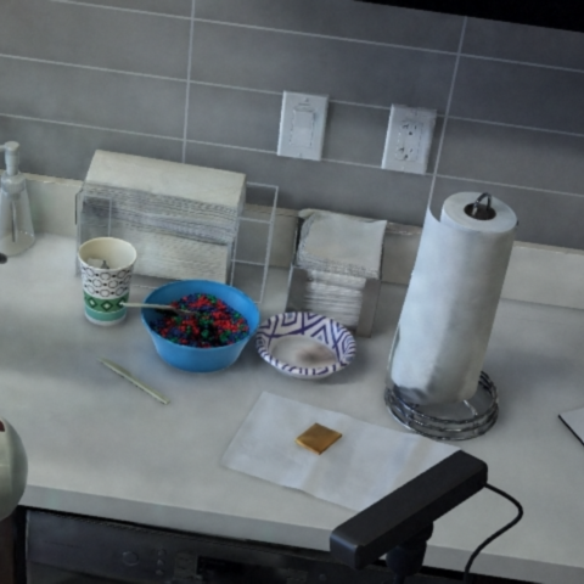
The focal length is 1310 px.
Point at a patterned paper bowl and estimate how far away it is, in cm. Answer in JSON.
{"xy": [287, 349], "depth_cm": 198.3}
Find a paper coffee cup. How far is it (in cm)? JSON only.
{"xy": [105, 297], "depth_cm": 195.0}
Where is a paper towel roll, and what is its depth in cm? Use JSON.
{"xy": [464, 243], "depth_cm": 171.1}
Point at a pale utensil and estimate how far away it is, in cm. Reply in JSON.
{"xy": [122, 374], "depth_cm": 189.3}
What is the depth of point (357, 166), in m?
2.067
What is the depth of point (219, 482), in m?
1.733
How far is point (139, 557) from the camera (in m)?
1.736
